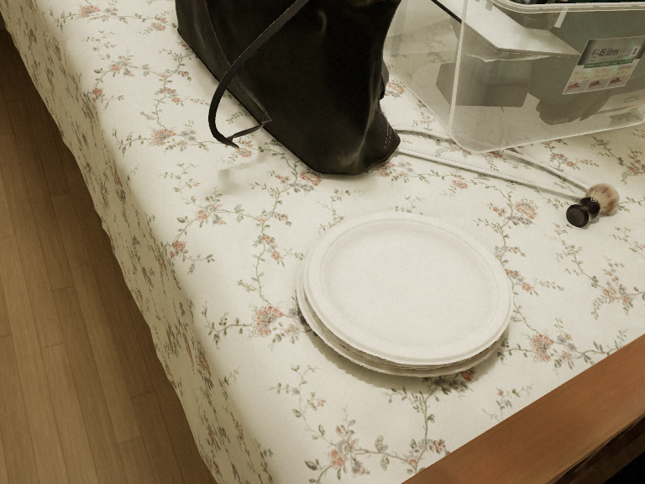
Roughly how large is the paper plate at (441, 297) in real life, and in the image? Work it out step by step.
Physical size ≈ 25.2 cm
Edges: (307, 256), (509, 320)
Apparent size = √((509 − 307)² + (320 − 256)²) = 212 px
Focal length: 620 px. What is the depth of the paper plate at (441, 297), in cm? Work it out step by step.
Distance from the camera = focal length × physical size / apparent size = 620 × 25.2 / 212 = 73.7 cm
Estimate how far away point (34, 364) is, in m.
1.431
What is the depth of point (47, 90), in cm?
133.6
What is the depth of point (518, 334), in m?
0.777
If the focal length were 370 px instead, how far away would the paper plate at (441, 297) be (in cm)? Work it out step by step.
Distance from the camera = focal length × physical size / apparent size = 370 × 25.2 / 212 = 44.0 cm
